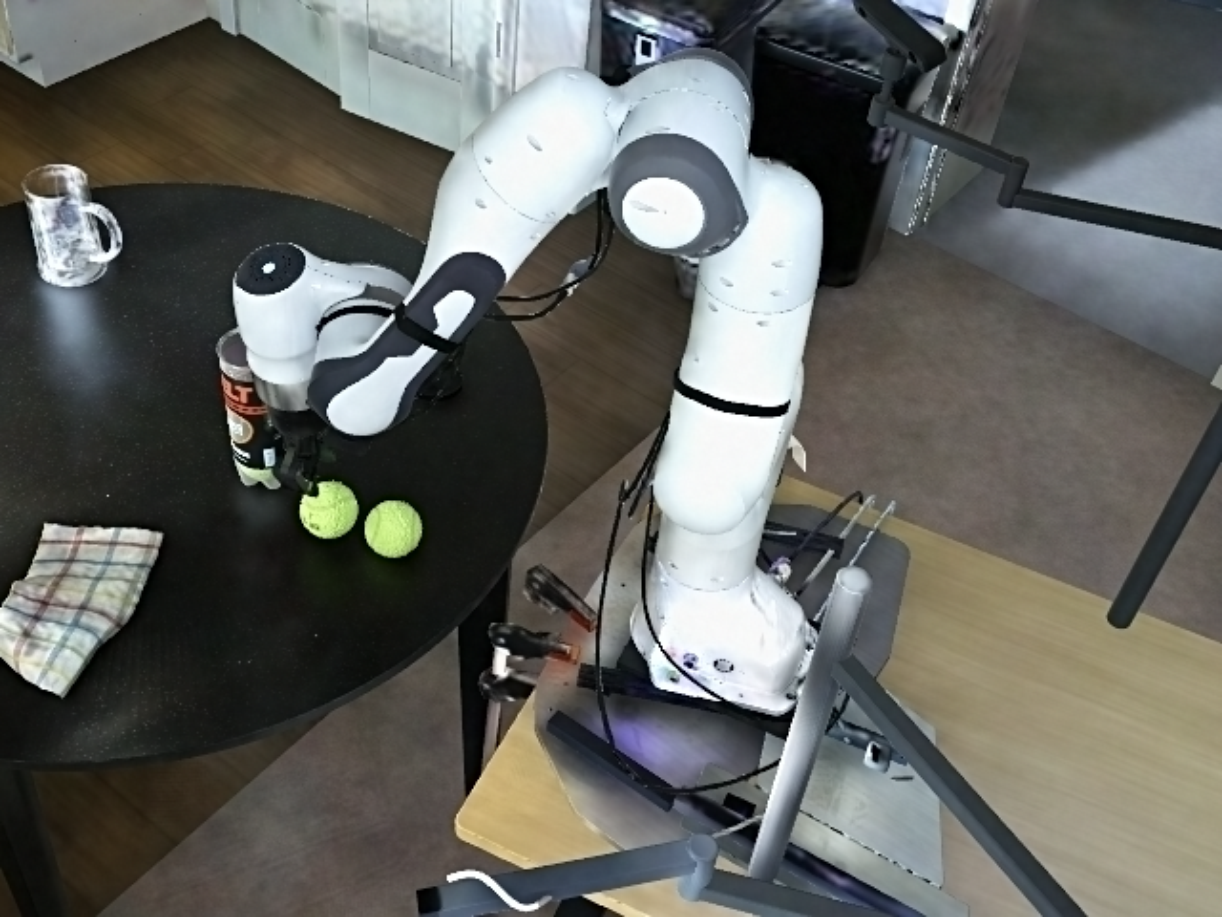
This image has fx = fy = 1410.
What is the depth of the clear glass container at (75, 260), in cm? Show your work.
True span ≈ 16.8 cm
Opposite edges: (63, 164), (86, 284)
Span in pixels = √((86 − 63)² + (284 − 164)²) = 122 px
Depth = focal length × true span ÷ span in pixels = 1410 × 16.8 ÷ 122 = 194.2 cm
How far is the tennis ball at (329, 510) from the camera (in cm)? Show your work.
True span ≈ 6.6 cm
Opposite edges: (307, 527), (352, 493)
Span in pixels = √((352 − 307)² + (527 − 493)²) = 56 px
Depth = focal length × true span ÷ span in pixels = 1410 × 6.6 ÷ 56 = 166.2 cm
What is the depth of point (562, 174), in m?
1.20
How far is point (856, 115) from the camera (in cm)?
309.4
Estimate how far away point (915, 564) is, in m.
1.83
